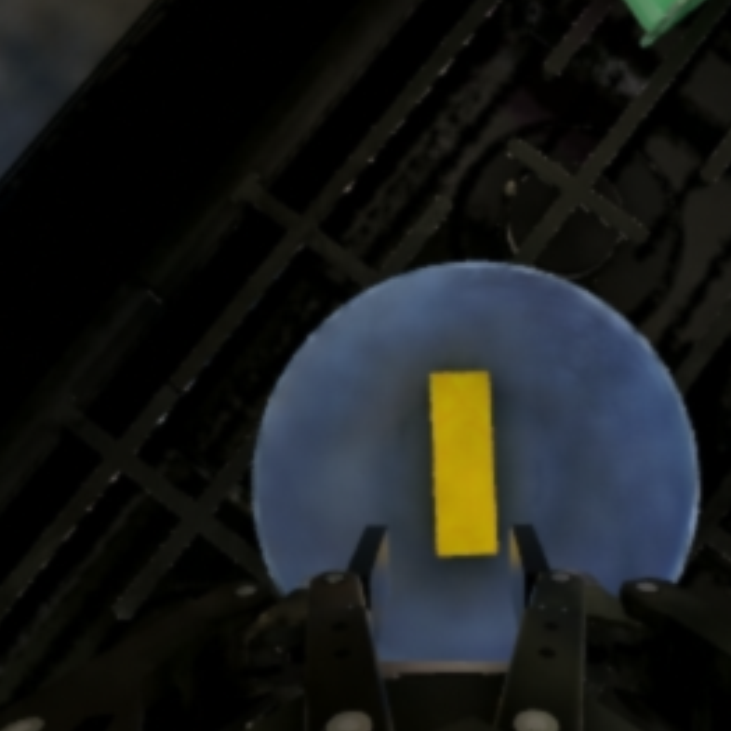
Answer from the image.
distance left right from fingers to the yellow block at (467, 481) (inches)?
0.3 in to the right
Robot hand: nearer to the surface at (684, 327) or to the surface at (29, 640)?
Options: the surface at (684, 327) | the surface at (29, 640)
the surface at (684, 327)
In 3D, how far are the fingertips from the stove at (37, 433)?
Options: 4.6 in | 19.0 in | 9.4 in
9.4 in
To aim at the surface at (486, 436), must I shift up or down in what my camera sees?
Options: down | up
up
How far must the end effector move forward until its tips are level with the surface at (486, 436)?
Options: 5.0 in | 3.2 in
3.2 in
Relative to my fingertips, how far to the side is the surface at (486, 436) (inches)?
0.6 in to the right
